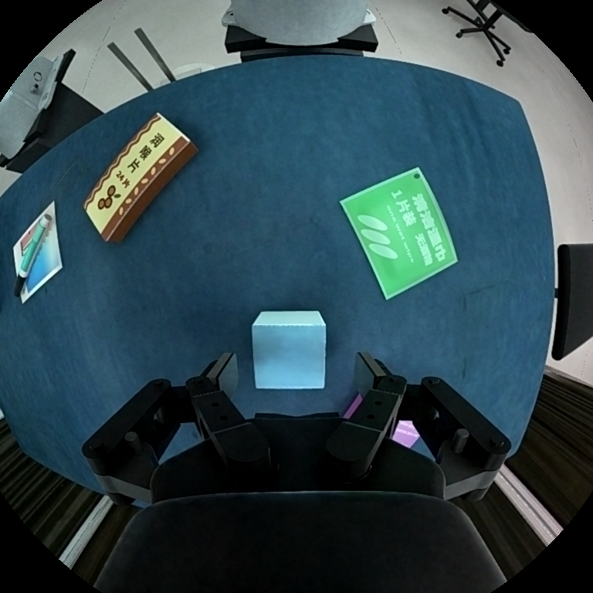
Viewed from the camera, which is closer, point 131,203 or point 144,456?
point 144,456

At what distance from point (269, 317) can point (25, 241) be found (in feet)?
1.271

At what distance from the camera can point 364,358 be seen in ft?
0.433

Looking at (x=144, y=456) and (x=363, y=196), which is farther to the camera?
(x=363, y=196)

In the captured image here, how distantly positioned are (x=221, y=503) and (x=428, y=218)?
0.237m

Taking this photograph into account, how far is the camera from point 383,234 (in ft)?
0.642

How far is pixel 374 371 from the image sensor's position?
0.115 meters

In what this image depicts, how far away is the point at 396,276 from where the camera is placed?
202 millimetres

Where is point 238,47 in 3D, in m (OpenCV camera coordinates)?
(-0.064, -0.276, 0.164)

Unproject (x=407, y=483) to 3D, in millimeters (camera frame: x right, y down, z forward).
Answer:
(28, 48, 45)

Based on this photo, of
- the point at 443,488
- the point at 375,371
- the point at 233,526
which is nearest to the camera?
the point at 233,526

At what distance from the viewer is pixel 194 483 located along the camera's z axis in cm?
4.6

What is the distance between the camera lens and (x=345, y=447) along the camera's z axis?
53 mm

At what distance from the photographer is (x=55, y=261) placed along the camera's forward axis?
0.196m

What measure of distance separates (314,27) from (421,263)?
0.877 feet

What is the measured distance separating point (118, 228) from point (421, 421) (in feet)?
0.883

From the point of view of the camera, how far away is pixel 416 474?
4.7 cm
